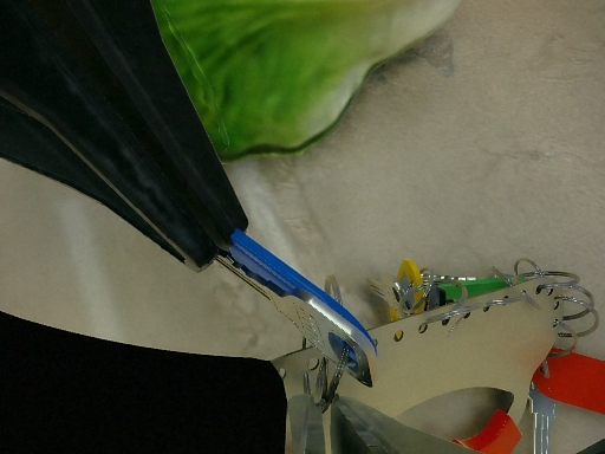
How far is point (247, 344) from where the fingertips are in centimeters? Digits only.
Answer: 11.1
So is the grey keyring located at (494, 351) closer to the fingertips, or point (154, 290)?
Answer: grey keyring
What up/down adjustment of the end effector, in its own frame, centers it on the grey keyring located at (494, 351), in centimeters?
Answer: down: 3.6
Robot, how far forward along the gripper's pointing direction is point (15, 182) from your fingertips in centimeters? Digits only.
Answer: 15.2
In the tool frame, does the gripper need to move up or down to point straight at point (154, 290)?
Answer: down
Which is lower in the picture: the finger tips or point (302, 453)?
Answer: point (302, 453)
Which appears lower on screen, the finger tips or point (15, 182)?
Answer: the finger tips
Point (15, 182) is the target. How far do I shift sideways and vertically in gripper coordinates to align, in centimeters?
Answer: left: 15.6, down: 1.5
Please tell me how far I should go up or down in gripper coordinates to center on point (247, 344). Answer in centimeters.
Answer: down: 6.6
